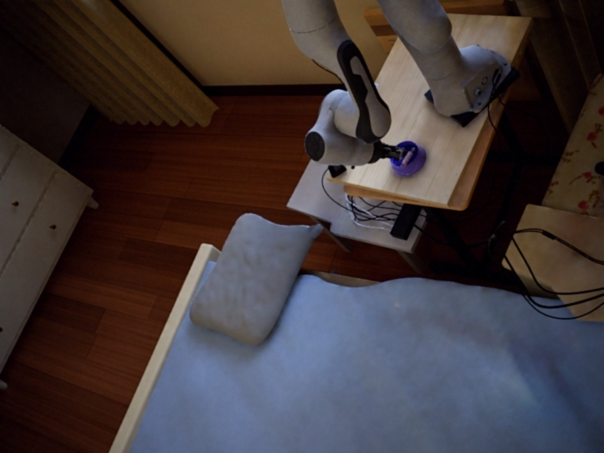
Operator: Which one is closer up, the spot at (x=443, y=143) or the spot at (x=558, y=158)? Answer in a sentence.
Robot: In the comparison between the spot at (x=443, y=143) and the spot at (x=558, y=158), the closer to the camera is the spot at (x=443, y=143).
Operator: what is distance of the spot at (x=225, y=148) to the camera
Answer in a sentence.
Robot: Seen from the camera, the spot at (x=225, y=148) lies at a depth of 3.49 m.
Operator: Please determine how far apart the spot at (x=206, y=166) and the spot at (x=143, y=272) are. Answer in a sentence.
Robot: The vector from the spot at (x=206, y=166) to the spot at (x=143, y=272) has a length of 0.59 m.
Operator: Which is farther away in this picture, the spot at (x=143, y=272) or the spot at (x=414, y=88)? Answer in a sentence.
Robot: Of the spot at (x=143, y=272) and the spot at (x=414, y=88), the more remote from the camera is the spot at (x=143, y=272).
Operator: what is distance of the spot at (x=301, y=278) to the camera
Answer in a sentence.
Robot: The picture puts the spot at (x=301, y=278) at a depth of 2.31 m.
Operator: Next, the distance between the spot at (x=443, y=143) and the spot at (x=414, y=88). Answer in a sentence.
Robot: Measured point to point, the spot at (x=443, y=143) and the spot at (x=414, y=88) are 0.24 m apart.
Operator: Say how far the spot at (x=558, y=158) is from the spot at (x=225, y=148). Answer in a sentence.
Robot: The segment joining the spot at (x=558, y=158) and the spot at (x=225, y=148) has a length of 1.63 m.
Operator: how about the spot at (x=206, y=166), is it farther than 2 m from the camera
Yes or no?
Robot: Yes.
